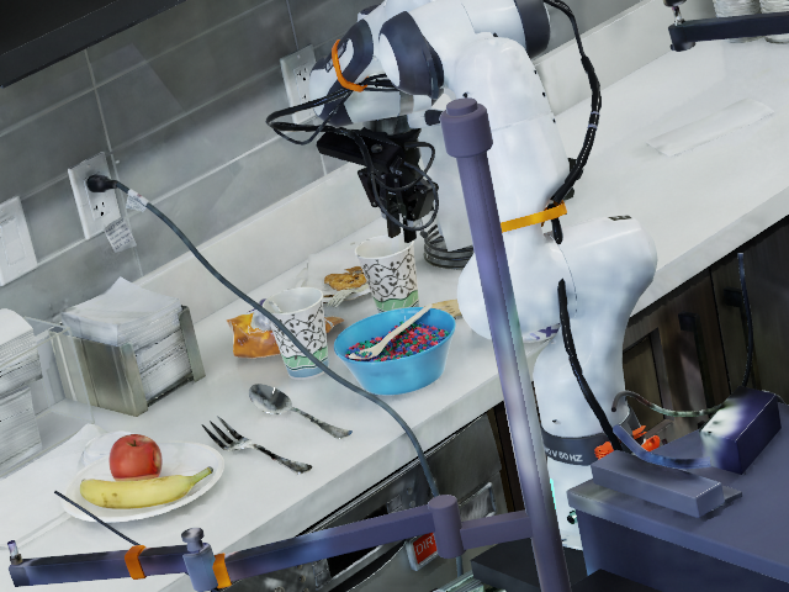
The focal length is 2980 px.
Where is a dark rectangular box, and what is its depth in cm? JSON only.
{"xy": [760, 412], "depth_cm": 350.5}
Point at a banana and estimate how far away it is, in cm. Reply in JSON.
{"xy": [144, 492], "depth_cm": 397.7}
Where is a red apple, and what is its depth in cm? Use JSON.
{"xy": [137, 456], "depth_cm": 400.1}
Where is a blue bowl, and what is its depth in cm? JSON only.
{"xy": [380, 375], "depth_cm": 413.2}
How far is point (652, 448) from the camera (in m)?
3.693
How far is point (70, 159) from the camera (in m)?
4.346
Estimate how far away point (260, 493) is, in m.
3.963
